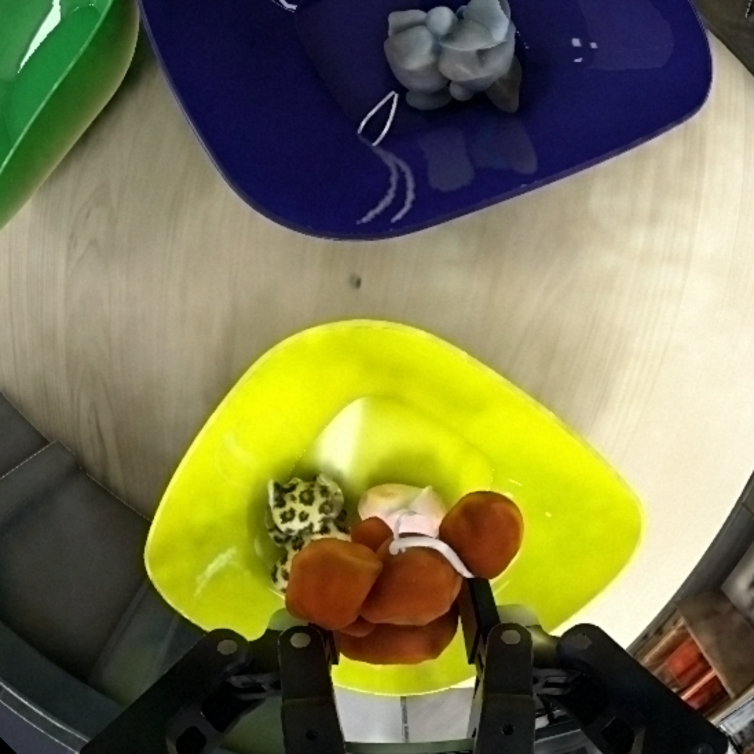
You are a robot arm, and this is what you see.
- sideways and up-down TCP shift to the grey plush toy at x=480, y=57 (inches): 1 to the right; 7 up
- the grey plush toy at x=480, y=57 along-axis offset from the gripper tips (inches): 1
